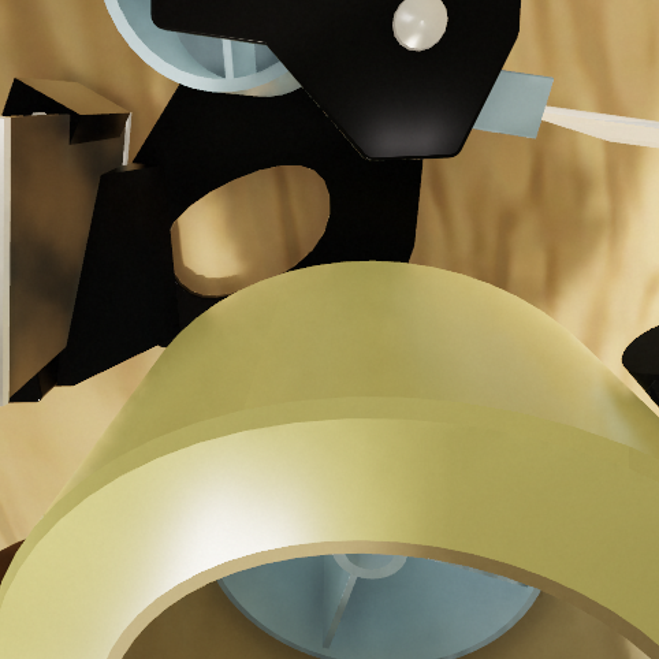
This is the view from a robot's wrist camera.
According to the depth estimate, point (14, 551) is 9.9 cm from the camera.
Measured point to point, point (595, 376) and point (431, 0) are 5.6 cm apart.
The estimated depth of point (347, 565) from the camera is 10.9 cm.
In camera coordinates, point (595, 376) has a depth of 7.0 cm.
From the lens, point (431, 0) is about 5.8 cm away.
